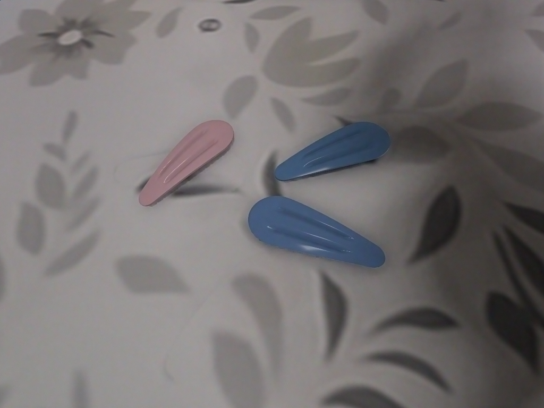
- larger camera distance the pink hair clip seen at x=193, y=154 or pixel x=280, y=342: The pink hair clip seen at x=193, y=154.
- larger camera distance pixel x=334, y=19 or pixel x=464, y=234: Pixel x=334, y=19.
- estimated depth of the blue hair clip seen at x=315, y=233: 0.088 m.
